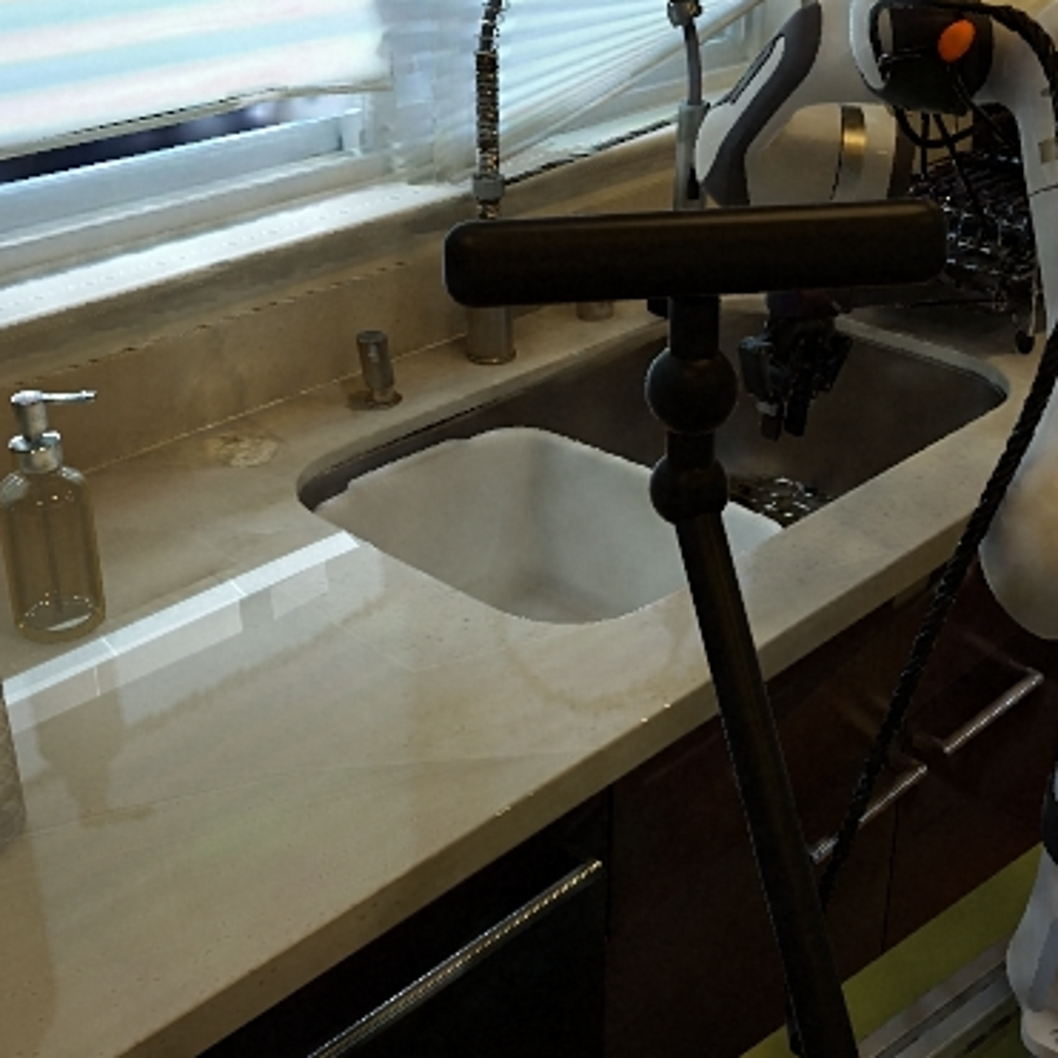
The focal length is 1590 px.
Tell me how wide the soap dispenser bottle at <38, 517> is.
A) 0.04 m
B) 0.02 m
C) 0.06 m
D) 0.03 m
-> C)
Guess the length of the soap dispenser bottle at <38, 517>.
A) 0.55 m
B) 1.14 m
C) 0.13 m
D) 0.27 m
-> C)
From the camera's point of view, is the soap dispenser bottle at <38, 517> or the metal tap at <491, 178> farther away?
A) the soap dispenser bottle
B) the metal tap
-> B)
